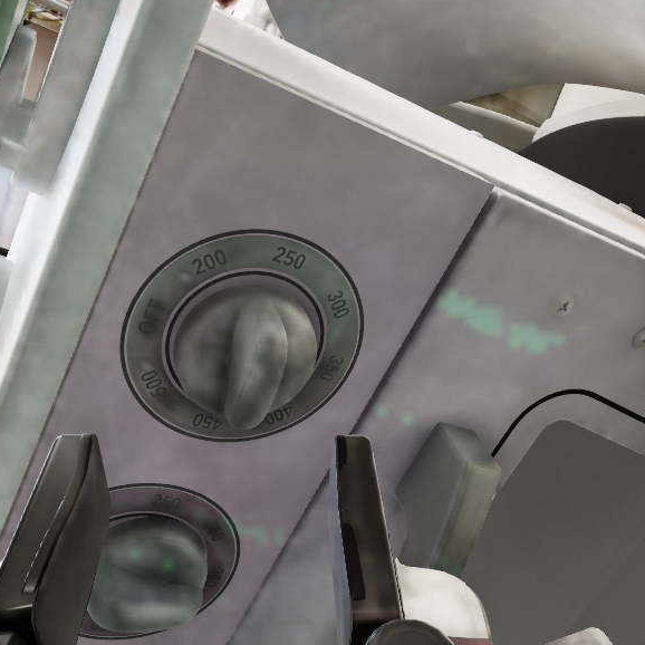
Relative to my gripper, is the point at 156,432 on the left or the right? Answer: Left, that's it.
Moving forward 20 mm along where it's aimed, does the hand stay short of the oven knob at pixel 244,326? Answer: Yes
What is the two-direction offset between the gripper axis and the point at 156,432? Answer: Move 20 mm left and 25 mm down.
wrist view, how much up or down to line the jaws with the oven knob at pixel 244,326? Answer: 11 mm up.
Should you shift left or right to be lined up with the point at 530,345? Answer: Right!
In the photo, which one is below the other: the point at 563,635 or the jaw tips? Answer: The point at 563,635 appears below the jaw tips in the photo.
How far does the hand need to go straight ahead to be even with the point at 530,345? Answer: 59 mm along the approach axis.
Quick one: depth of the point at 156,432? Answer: It's roughly 173 mm from the lens.
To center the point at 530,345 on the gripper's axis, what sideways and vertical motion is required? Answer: Move 79 mm right and 14 mm down.
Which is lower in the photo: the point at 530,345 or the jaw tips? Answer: In the photo, the jaw tips appear lower than the point at 530,345.
